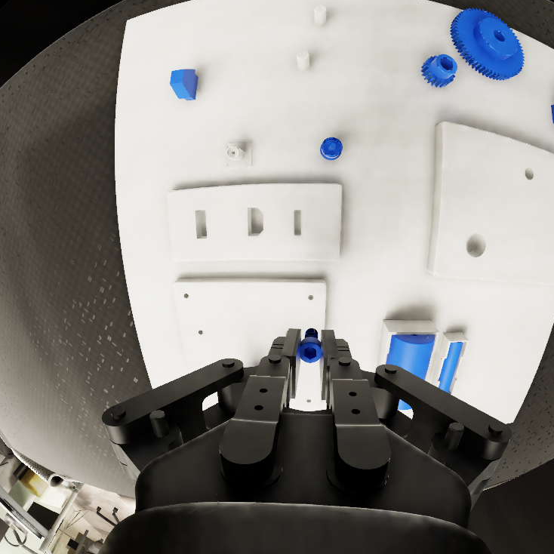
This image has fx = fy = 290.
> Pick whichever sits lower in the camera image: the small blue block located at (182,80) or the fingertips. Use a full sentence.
The fingertips are lower in the camera image.
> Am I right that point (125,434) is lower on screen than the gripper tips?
Yes.
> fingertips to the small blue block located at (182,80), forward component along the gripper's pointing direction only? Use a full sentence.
The approach-axis offset between the TCP and the small blue block located at (182,80) is 1.6 centimetres.
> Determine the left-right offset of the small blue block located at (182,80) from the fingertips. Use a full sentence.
To be in line with the small blue block located at (182,80), the fingertips should slide 7.7 centimetres to the left.
